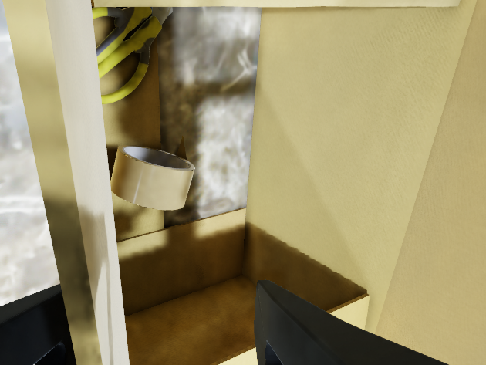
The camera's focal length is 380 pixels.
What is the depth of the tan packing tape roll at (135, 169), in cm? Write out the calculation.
Physical size ≈ 8.7 cm
Opposite edges: (115, 161), (191, 177)
Apparent size = √((191 − 115)² + (177 − 161)²) = 78 px
Distance from the camera = focal length × physical size ÷ apparent size = 380 × 8.7 ÷ 78 = 42.4 cm
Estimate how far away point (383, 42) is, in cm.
34.9
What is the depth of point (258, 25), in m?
0.491
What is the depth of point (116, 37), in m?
0.400
